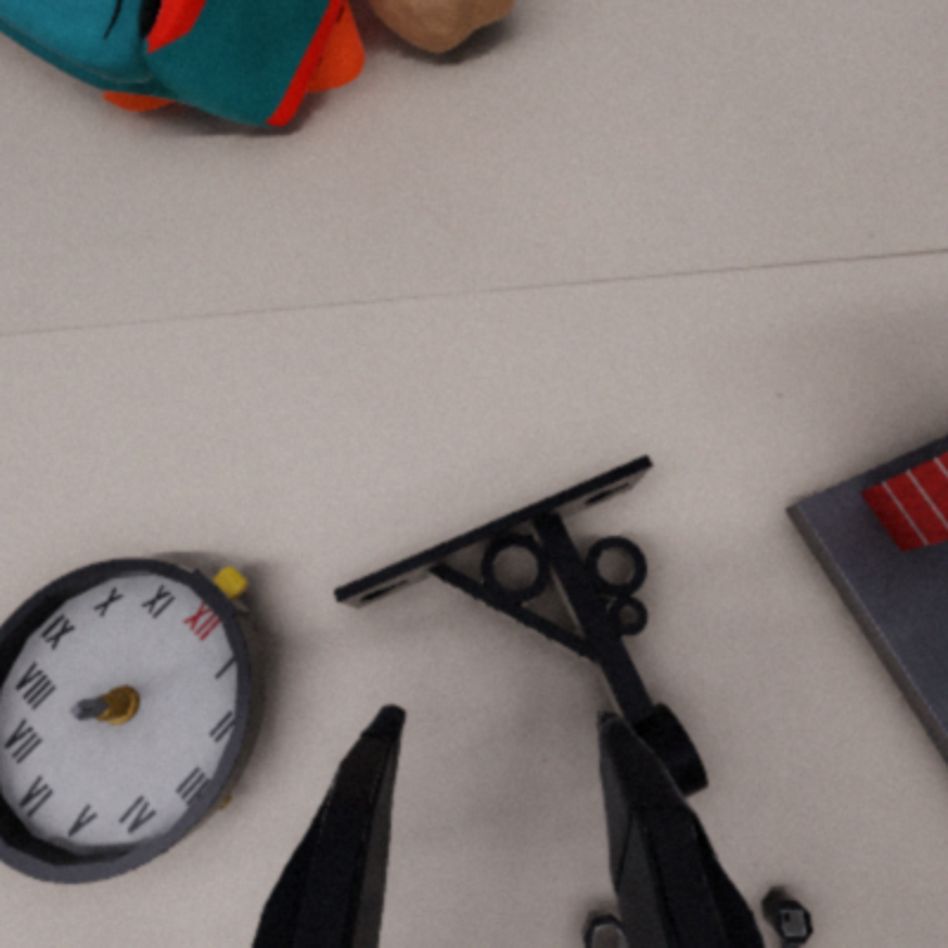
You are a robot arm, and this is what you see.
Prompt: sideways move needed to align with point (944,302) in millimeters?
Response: right by 198 millimetres

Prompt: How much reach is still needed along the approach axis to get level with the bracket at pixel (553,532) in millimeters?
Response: 77 millimetres

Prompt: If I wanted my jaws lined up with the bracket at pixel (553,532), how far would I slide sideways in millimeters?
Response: right by 23 millimetres

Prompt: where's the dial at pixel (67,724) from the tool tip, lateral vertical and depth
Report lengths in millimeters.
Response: left by 141 millimetres; down by 55 millimetres; forward by 40 millimetres

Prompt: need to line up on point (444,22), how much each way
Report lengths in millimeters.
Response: left by 18 millimetres; up by 168 millimetres

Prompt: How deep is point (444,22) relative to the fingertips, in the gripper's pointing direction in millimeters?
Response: 256 millimetres

